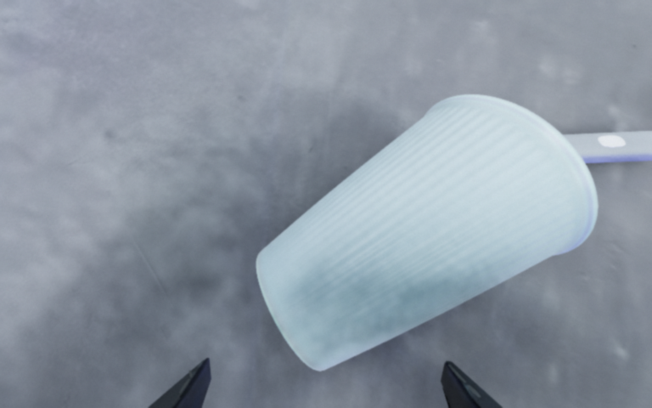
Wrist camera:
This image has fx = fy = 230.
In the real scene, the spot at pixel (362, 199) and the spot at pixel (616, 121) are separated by 22.9cm, point to point.
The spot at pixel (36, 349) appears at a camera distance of 12.2cm.
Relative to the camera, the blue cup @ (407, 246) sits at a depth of 7.3cm.
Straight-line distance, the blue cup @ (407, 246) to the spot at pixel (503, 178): 3.6cm.
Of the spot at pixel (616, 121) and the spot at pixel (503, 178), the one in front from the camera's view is the spot at pixel (503, 178).
